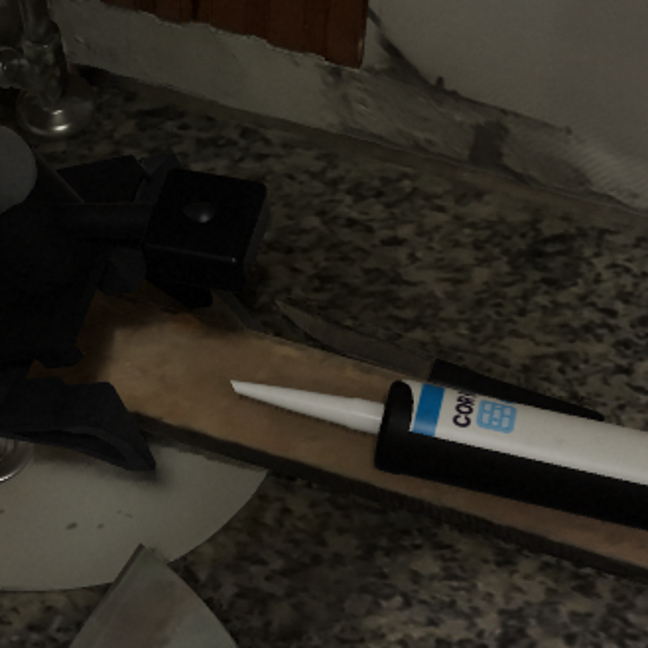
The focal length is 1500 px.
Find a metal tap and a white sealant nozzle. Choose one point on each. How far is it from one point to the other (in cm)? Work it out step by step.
Metal tap: pixel (69, 95), depth ≈ 93.8 cm
White sealant nozzle: pixel (349, 408), depth ≈ 78.8 cm
Offset in the image plane ≈ 25.6 cm
Depth offset = 93.8 − 78.8 = 15.0 cm
Straight-line distance = √(offset in the image plane² + depth offset²) = √(25.6² + 15.0²) = 29.7 cm
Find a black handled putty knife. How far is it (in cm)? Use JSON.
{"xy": [156, 633], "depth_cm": 78.3}
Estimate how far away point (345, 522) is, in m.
0.819
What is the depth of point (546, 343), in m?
0.868
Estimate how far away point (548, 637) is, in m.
0.788
